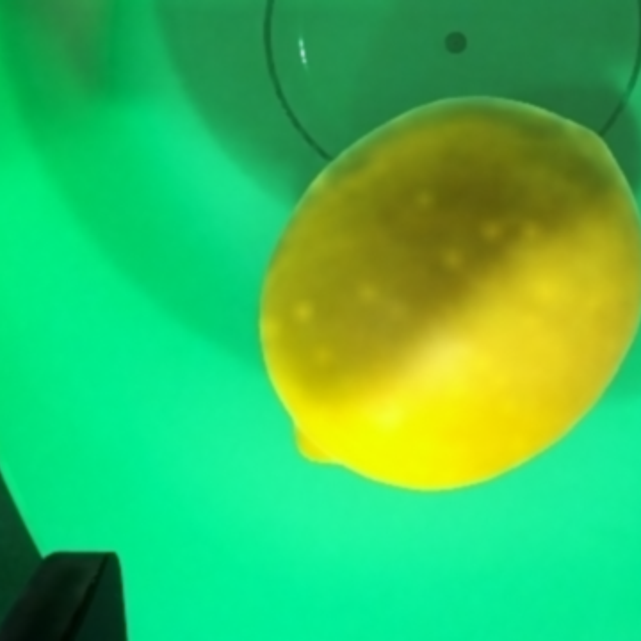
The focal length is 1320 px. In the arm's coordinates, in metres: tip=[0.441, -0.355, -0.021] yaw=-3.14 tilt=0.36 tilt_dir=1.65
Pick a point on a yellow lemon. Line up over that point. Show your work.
Yellow lemon: at (485, 307)
Spot straight below the gripper: (446, 304)
Error right in the image ≈ 0.005 m
Error up in the image ≈ 0.000 m
Image right, in the arm's axes = (cos(yaw), sin(yaw)) = (cos(-3.14), sin(-3.14)) = (-1.000, -0.002)
Image up, in the arm's axes = (-sin(yaw), cos(yaw)) = (0.002, -1.000)
Move = error right × image right + error up × image up = 0.005 × (-1.000, -0.002) + 0.000 × (0.002, -1.000) = (-0.005, 0.000) m
Goal = tip + move = (0.441, -0.355) + (-0.005, 0.000) = (0.436, -0.355) m
Length of the move = √((-0.005)² + 0.000²) = 0.005 m
Lined up before the move (within 0.02 m)? 0.005 < 0.02, so yes
